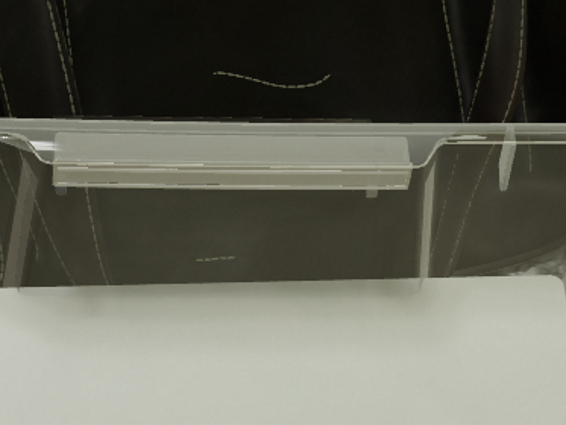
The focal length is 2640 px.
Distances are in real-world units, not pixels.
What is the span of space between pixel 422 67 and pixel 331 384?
0.797 ft

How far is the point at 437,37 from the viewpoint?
1.216 meters

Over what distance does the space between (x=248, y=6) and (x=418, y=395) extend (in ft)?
0.800

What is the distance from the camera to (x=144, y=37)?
118.3 centimetres

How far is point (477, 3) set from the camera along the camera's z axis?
1.213 meters

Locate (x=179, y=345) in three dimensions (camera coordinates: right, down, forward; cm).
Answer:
(-4.0, 5.1, 102.1)

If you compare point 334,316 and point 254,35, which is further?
point 254,35

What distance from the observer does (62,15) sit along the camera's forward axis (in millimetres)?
1169

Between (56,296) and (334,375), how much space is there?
0.112 m

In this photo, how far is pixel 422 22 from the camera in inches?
47.73

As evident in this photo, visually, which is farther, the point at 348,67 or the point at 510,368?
the point at 348,67

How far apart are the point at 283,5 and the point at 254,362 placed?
232 mm

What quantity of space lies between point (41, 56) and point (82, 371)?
185mm

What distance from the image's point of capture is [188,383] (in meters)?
1.014

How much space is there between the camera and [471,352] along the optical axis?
3.398ft

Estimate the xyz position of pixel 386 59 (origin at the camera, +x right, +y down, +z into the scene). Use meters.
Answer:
(0.047, -0.070, 1.214)

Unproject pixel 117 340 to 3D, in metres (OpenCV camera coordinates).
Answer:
(-0.064, 0.049, 1.019)

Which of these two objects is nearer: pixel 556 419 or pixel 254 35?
pixel 556 419

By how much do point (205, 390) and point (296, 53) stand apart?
23.9cm

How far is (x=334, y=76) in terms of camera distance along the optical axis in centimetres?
120.9

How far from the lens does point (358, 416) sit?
1.016 m
